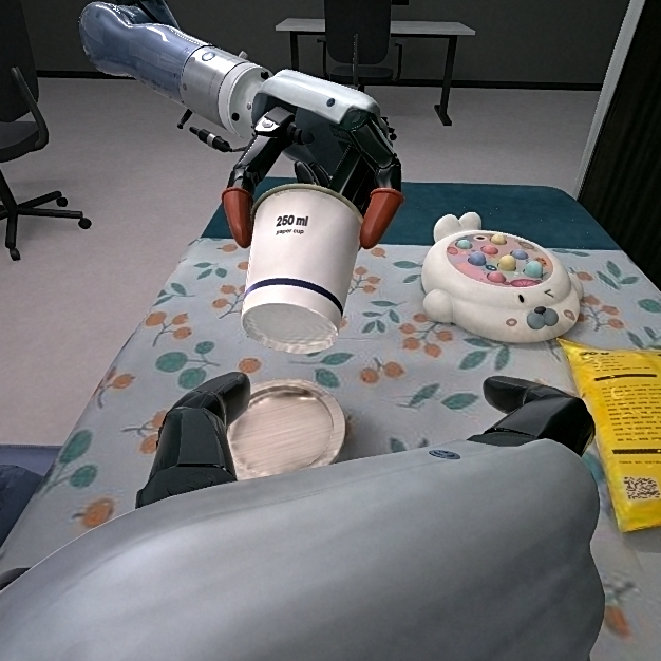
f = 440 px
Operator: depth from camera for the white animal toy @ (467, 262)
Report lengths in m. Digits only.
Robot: 0.581
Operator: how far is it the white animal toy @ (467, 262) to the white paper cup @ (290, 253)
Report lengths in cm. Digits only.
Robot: 41.2
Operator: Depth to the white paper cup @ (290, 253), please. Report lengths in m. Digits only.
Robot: 0.229
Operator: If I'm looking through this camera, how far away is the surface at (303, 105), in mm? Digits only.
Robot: 287
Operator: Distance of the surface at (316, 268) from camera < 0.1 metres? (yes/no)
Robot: No
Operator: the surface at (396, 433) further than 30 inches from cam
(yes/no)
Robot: No
